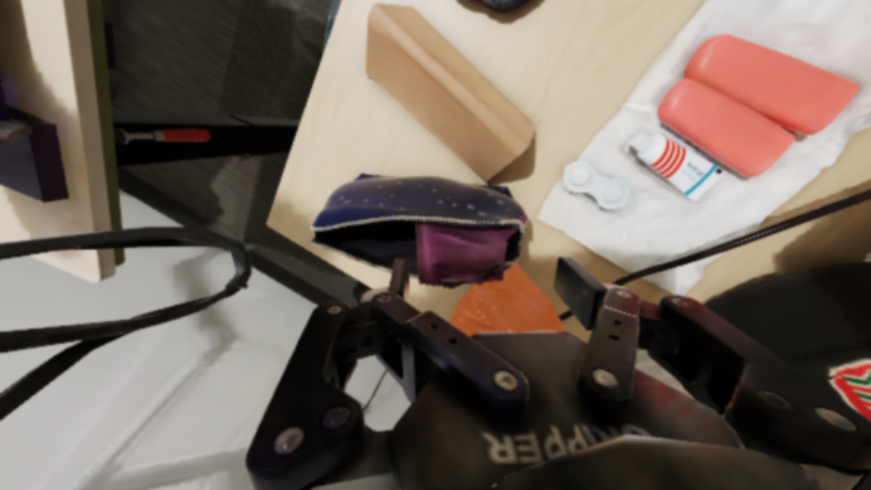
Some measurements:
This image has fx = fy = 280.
Prompt: Which is the closer one to the gripper tips, the brown elongated block @ (x=459, y=100) or the small toothpaste @ (x=689, y=181)? Tell me briefly.
Response: Looks like the brown elongated block.

Prompt: From the wrist camera, does the red case @ (x=808, y=108) show up left or right of the gripper? Tell me briefly.
Response: Easy: right.

Prompt: What's the planar correction from the current tool axis to the navy pouch @ (x=359, y=209)? [centimetres] Answer in a sentence.
Response: 8.2 centimeters to the left and 2.2 centimeters up should do it.

Prompt: up/down in my cam frame to face the red case @ (x=808, y=108)
Answer in a sentence.
Response: The gripper should go up.

Prompt: Estimate the distance between the camera and the navy pouch @ (x=359, y=209). [centimetres] Tell me briefly.
Response: 21.0 centimeters or so.

Prompt: Tell me the sideways distance I'd have to cover to line up with the spot at pixel (x=684, y=190). [centimetres] Tell me briefly.
Response: Maybe 21.5 centimeters to the right.

